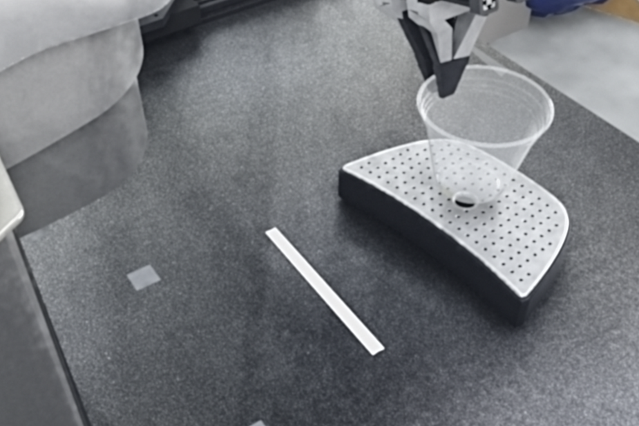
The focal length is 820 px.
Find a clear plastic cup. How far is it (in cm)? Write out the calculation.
Location: (513, 108)
Edges: (429, 145), (553, 115)
Span in pixels = sqrt((553 - 429)**2 + (145 - 115)**2) = 128 px
Actual span ~ 8.9 cm
Distance = focal length * actual span / span in pixels = 820 * 8.9 / 128 = 57.0 cm
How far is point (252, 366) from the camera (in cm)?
58.0
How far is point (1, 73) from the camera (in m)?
0.328
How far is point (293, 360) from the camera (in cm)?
58.2
